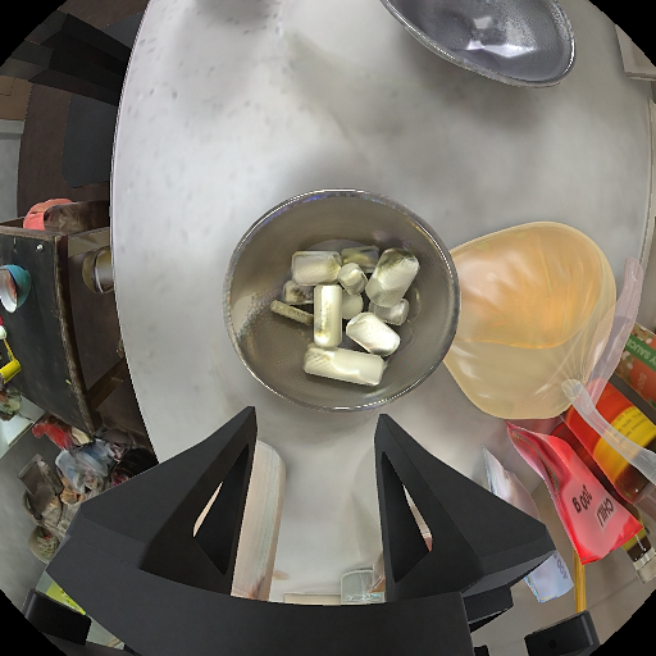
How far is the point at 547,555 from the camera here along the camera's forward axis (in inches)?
1.23

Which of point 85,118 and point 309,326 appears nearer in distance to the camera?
point 309,326

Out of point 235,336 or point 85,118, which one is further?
point 85,118

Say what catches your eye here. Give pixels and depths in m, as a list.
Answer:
- red packet (564, 482): 0.157 m
- white chunk (322, 323): 0.188 m
- pale food cylinder (338, 368): 0.190 m

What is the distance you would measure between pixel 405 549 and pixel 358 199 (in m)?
0.16

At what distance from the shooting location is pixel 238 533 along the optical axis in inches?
3.13

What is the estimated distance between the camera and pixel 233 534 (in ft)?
0.24

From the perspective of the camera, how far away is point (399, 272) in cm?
16.8

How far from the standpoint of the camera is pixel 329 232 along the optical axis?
0.19 metres

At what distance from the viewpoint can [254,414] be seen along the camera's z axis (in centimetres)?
10.4

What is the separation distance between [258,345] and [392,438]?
13.1cm

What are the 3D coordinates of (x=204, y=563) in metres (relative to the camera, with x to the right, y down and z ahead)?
(-0.030, 0.058, 0.050)

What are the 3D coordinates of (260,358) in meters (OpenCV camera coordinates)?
(-0.046, 0.021, 0.194)

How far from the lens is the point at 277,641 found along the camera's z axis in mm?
22

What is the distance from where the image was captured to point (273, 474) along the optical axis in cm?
25.2

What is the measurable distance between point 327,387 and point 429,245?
122 mm

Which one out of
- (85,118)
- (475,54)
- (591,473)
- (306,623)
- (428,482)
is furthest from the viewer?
(85,118)

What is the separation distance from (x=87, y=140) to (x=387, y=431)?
1.07 m
